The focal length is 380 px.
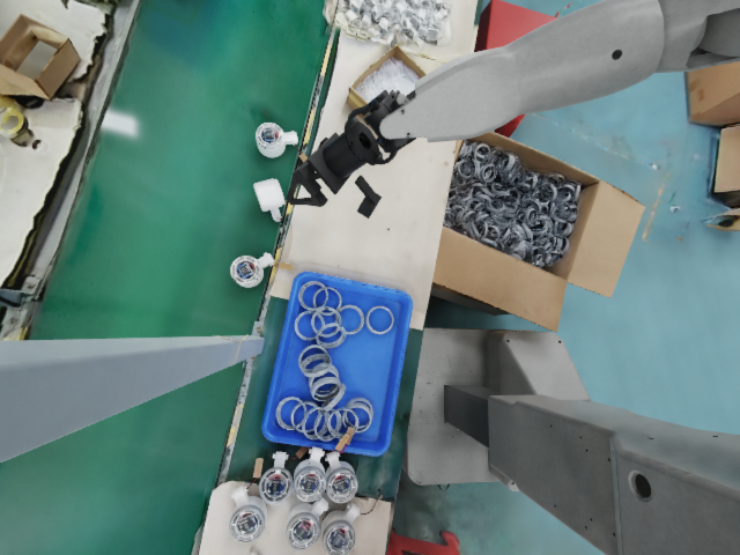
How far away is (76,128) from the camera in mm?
749

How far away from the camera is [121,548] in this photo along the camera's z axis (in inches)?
26.59

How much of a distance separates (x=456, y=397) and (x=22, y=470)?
3.311 feet

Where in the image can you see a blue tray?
[369,356]

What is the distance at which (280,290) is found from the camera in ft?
2.556

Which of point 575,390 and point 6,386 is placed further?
point 575,390

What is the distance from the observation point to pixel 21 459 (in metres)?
0.669

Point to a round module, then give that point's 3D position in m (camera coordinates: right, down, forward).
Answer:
(305, 532), at (-0.114, 0.451, 0.675)

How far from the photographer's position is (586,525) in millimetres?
599

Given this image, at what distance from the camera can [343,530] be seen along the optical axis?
68.9 cm

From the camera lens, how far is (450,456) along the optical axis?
1.247m

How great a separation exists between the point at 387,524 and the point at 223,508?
31.2 centimetres

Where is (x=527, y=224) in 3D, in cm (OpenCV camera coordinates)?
(53.0, -17.7, 128.1)

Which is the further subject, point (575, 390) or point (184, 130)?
point (575, 390)

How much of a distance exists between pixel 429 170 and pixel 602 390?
4.523 feet

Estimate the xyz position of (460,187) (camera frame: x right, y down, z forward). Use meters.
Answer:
(0.318, -0.314, 1.334)

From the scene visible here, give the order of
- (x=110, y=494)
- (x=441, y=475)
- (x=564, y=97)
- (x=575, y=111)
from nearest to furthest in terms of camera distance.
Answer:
(x=564, y=97) < (x=110, y=494) < (x=441, y=475) < (x=575, y=111)

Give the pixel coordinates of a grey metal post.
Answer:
(54, 386)

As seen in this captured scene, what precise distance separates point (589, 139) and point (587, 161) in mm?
113

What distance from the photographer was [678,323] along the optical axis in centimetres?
175.9

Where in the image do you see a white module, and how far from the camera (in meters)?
(268, 197), 0.750 meters
